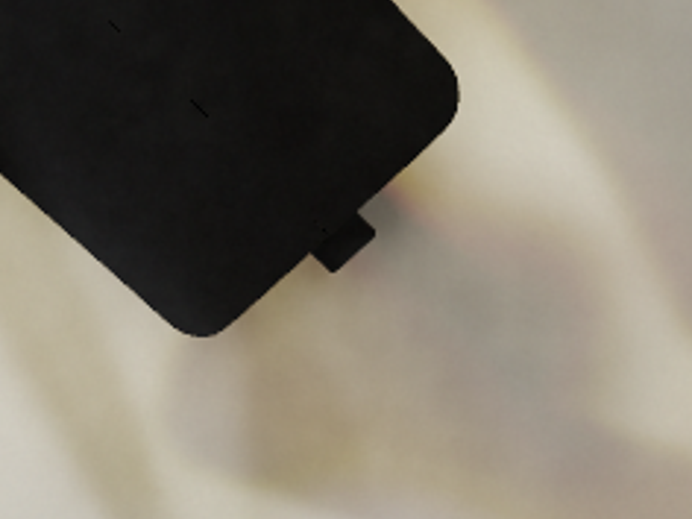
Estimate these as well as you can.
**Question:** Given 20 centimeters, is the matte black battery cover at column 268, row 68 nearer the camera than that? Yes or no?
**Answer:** yes

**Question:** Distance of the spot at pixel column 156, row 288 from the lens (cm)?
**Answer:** Depth: 10.6 centimeters.

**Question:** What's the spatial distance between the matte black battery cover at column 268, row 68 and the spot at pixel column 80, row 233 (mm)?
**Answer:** Just about 23 millimeters.

